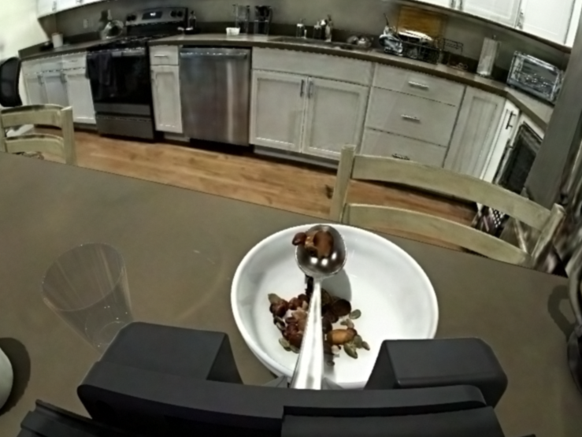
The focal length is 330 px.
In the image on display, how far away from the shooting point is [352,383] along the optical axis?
183mm

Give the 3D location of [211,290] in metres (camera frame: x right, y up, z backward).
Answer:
(-0.082, -0.074, -0.330)

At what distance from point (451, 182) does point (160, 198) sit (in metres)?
0.509

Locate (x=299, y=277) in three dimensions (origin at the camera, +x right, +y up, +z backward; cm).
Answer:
(0.8, -5.6, -31.3)

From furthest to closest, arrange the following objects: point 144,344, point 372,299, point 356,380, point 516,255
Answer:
point 516,255 > point 372,299 > point 356,380 > point 144,344

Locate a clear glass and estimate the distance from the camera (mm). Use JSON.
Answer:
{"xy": [101, 294], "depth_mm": 271}

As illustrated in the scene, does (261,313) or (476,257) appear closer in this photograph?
(261,313)

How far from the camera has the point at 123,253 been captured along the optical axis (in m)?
0.365

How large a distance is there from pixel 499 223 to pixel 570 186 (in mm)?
717

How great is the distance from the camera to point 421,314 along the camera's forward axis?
25.0cm

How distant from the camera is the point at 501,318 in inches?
12.21

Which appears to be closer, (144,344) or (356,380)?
(144,344)

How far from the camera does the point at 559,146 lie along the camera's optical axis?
2.728 ft

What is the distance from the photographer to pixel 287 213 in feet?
1.464

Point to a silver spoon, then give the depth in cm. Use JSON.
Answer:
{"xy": [311, 379], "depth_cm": 13.9}

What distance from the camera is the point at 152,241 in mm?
386

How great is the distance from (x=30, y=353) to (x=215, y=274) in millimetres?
221

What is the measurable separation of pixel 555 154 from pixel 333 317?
1067 mm

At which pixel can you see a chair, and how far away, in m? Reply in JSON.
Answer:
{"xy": [409, 221], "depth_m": 0.634}

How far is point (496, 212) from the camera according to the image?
1.500 metres
